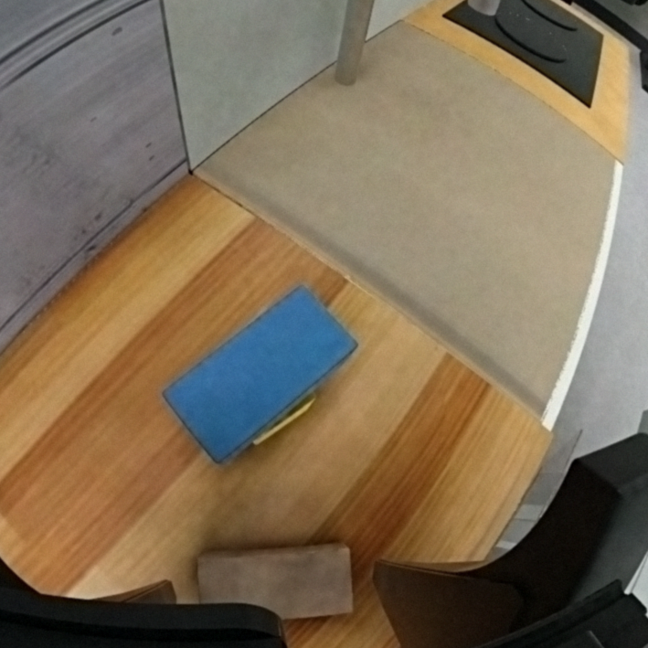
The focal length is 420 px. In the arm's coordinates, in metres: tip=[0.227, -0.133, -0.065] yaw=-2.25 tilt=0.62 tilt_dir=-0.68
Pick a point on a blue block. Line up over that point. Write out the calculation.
Blue block: pixel (289, 342)
Where the gripper would land: (273, 579)
Gap right in the image ≈ 0.011 m
Gap up in the image ≈ 0.082 m
Image right, in the arm's axes = (cos(yaw), sin(yaw)) = (cos(-2.25), sin(-2.25)) = (-0.628, -0.778)
Image up, in the arm's axes = (-sin(yaw), cos(yaw)) = (0.778, -0.628)
Move = gap right × image right + gap up × image up = 0.011 × (-0.628, -0.778) + 0.082 × (0.778, -0.628) = (0.057, -0.060) m
Goal = tip + move = (0.227, -0.133) + (0.057, -0.060) = (0.284, -0.193) m
Distance to move = √(0.057² + (-0.060)²) = 0.083 m
Lined up before the move (within 0.02 m)? 0.083 ≥ 0.02, so no
